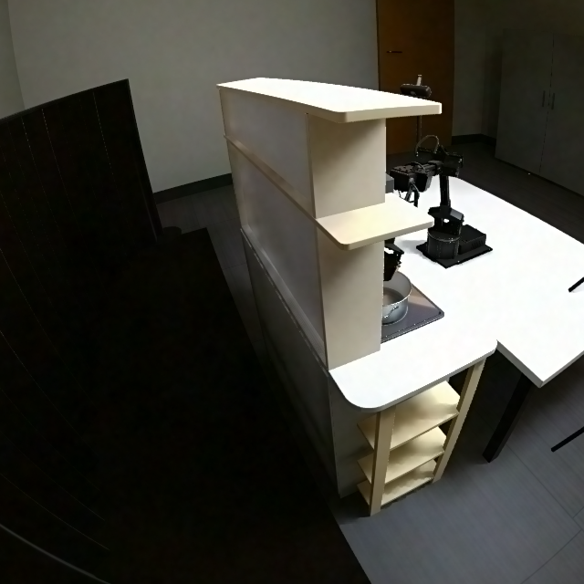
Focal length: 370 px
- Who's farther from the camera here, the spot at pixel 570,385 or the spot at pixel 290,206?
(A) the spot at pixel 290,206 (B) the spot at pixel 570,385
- B
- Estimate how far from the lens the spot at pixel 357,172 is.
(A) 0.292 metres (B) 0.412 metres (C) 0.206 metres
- B
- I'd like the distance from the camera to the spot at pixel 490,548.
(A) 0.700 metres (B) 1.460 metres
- A
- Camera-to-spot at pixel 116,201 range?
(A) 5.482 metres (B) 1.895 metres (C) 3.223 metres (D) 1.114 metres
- B
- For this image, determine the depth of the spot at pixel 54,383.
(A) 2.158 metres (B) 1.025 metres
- B
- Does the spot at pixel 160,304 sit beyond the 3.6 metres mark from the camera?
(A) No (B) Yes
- A
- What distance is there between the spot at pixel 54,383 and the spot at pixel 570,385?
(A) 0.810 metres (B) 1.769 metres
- B
